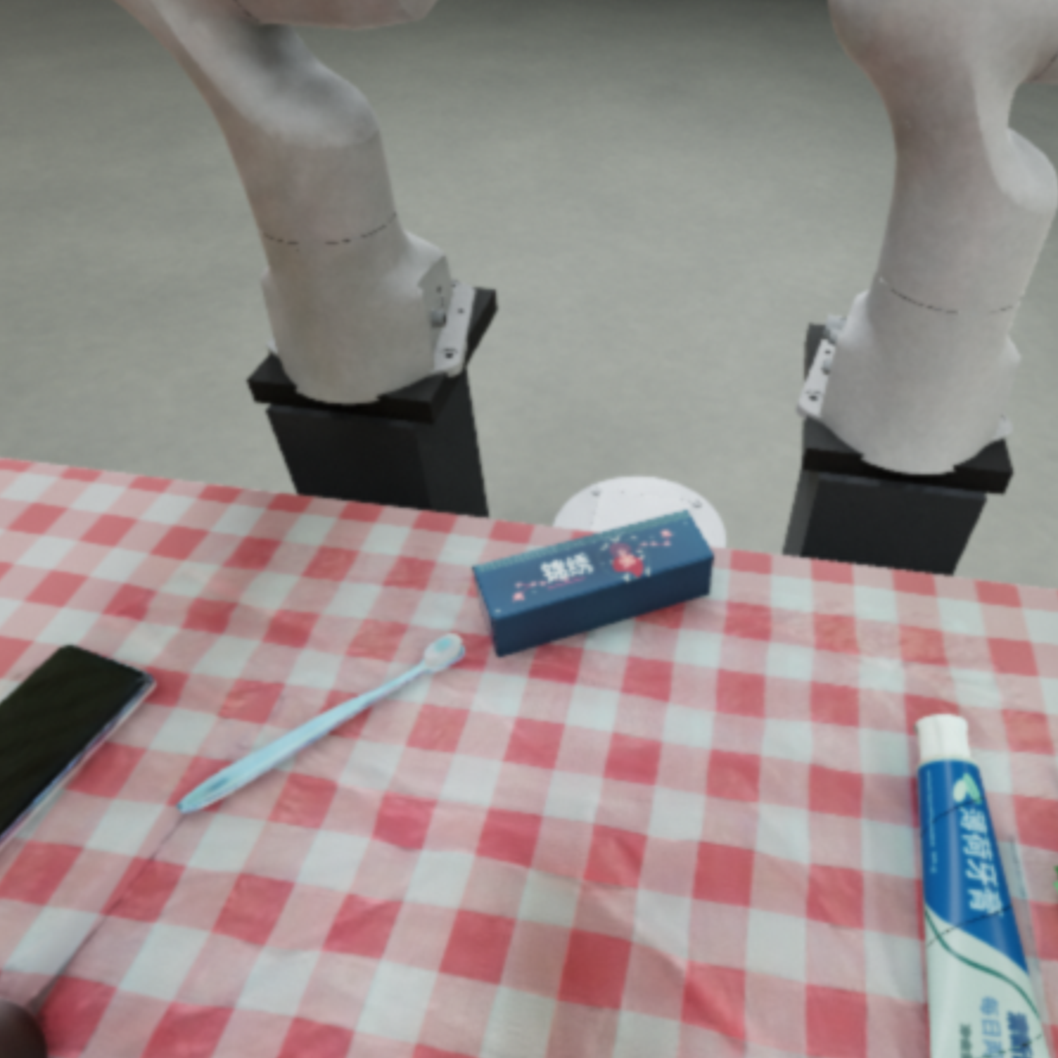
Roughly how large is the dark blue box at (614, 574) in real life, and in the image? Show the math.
True span: about 16.1 cm
Edge pixels: (481, 613), (709, 548)
Span in the image = sqrt((709 - 481)^2 + (613 - 548)^2) = 237 px
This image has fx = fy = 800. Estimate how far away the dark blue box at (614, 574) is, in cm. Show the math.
Depth = focal length * true span / span in the image = 800 * 16.1 / 237 = 54.3 cm
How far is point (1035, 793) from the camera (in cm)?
48.2
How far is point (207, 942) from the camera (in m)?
0.409
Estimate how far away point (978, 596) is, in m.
0.592
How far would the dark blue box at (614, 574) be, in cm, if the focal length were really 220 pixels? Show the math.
Depth = focal length * true span / span in the image = 220 * 16.1 / 237 = 14.9 cm
